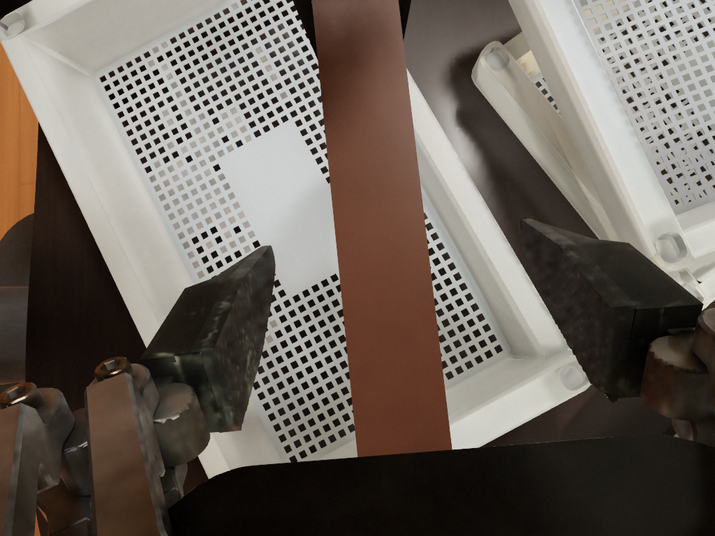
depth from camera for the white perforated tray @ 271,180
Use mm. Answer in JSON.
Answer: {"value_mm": 456}
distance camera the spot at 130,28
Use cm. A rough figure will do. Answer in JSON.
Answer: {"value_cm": 45}
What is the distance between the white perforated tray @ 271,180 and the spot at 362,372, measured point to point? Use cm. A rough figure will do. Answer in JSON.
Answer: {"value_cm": 36}
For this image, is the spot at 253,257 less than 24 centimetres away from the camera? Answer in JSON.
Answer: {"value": true}
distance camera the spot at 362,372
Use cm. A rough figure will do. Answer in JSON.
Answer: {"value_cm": 12}
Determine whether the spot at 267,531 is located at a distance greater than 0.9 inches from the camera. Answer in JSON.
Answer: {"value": true}
